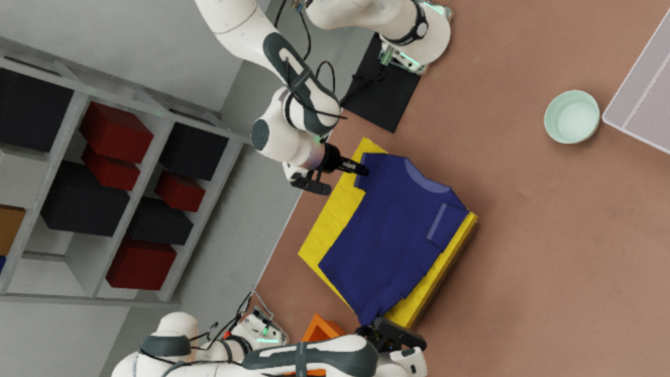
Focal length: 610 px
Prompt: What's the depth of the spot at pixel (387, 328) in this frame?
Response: It's 1.31 m away.

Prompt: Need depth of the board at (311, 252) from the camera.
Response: It's roughly 1.74 m from the lens.

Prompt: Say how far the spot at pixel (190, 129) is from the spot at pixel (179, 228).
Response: It comes to 0.54 m.

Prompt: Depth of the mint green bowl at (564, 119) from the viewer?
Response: Depth: 1.40 m.

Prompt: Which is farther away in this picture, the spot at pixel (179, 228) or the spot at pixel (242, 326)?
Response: The farther one is the spot at pixel (179, 228).

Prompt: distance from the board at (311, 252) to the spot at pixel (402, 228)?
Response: It's about 0.32 m.

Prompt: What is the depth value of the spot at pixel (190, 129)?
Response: Approximately 3.03 m.

